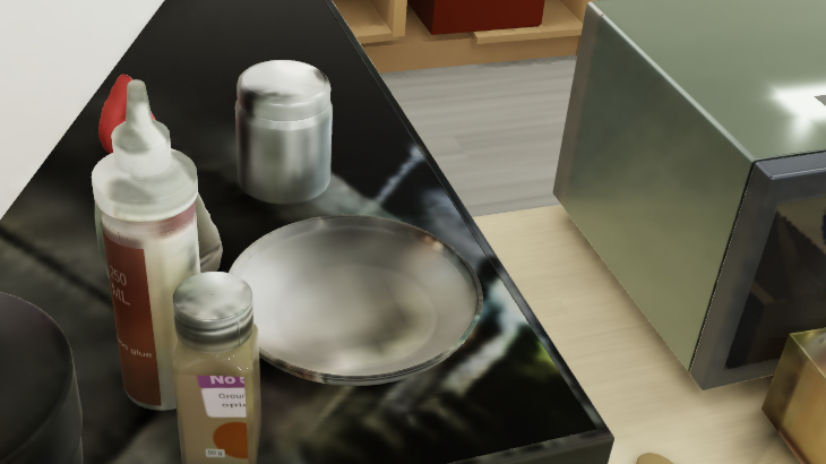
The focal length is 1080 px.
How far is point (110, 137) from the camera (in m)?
0.699
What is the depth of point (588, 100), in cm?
130.0
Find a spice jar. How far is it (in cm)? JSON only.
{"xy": [204, 421], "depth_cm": 49.4}
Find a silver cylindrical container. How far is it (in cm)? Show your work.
Position in the image: (277, 121)
Edge pixels: (284, 59), (284, 204)
Size in pixels = 204 - 59 = 145 px
Physical size ≈ 9.2 cm
Depth = focal length × physical size / size in pixels = 1080 × 9.2 / 145 = 68.5 cm
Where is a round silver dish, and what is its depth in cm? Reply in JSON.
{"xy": [323, 285], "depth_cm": 61.6}
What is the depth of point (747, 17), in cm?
127.6
